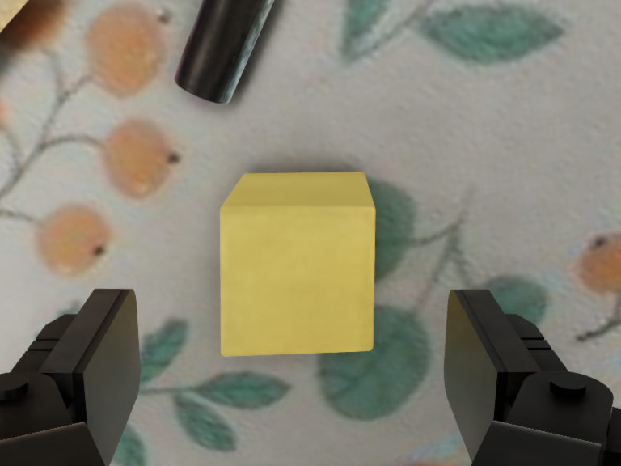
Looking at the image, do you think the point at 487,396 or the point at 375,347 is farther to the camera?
the point at 375,347

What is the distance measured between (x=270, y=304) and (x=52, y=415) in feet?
0.27

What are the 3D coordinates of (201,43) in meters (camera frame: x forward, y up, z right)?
(0.184, 0.043, -0.025)

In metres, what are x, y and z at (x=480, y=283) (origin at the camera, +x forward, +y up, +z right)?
(0.218, -0.014, 0.046)

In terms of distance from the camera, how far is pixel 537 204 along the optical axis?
0.694ft

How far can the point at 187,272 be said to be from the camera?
216 mm

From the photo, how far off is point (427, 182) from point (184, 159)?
0.06 metres

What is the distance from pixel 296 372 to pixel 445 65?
0.299 ft

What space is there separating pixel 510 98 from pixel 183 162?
0.275ft

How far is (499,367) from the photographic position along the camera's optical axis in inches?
4.72

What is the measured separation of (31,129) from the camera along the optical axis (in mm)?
205

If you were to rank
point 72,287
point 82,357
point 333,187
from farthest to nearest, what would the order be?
1. point 72,287
2. point 333,187
3. point 82,357

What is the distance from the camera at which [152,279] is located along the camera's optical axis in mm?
216

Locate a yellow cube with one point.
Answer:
(286,272)

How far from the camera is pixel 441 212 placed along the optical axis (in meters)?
0.21

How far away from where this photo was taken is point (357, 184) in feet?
0.64

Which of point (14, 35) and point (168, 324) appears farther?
point (168, 324)

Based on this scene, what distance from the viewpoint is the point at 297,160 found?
0.681 ft
